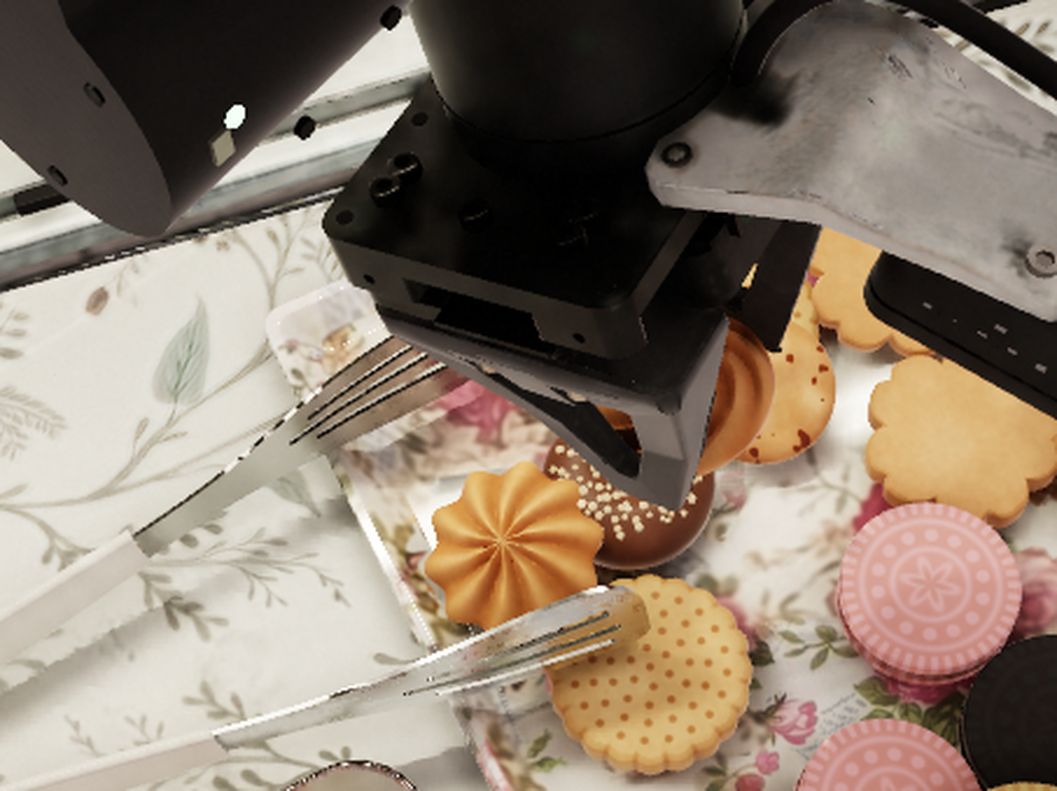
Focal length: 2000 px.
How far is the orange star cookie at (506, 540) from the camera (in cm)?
51.2
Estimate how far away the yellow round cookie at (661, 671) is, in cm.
51.3
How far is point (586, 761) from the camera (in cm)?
50.6
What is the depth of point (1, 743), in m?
0.515
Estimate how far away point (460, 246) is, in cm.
35.0
